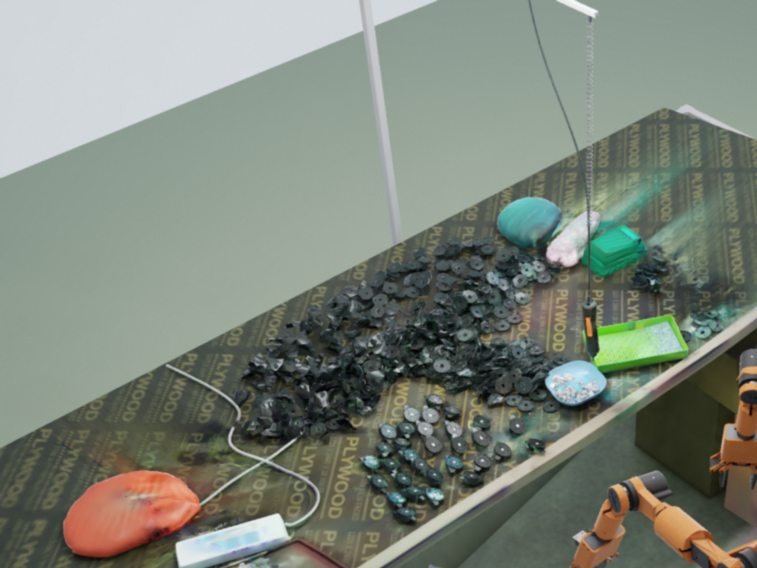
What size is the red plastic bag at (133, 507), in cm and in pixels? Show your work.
Actual span ≈ 29.3 cm
Edges: (64, 535), (187, 487)
Span in pixels = √((187 - 64)² + (535 - 487)²) = 132 px
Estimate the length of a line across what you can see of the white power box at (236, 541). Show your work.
Actual span ≈ 24.7 cm
Edges: (177, 559), (285, 527)
Span in pixels = √((285 - 177)² + (559 - 527)²) = 113 px
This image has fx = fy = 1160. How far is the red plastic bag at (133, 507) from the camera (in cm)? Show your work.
Depth = focal length × actual span / span in pixels = 1160 × 29.3 / 132 = 257.5 cm
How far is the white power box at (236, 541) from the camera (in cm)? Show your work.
Depth = focal length × actual span / span in pixels = 1160 × 24.7 / 113 = 253.6 cm
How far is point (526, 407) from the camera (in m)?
2.917
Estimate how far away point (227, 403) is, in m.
2.998
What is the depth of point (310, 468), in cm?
281.2
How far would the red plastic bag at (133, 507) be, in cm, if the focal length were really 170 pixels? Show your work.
Depth = focal length × actual span / span in pixels = 170 × 29.3 / 132 = 37.7 cm
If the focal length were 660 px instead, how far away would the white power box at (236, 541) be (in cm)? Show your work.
Depth = focal length × actual span / span in pixels = 660 × 24.7 / 113 = 144.3 cm
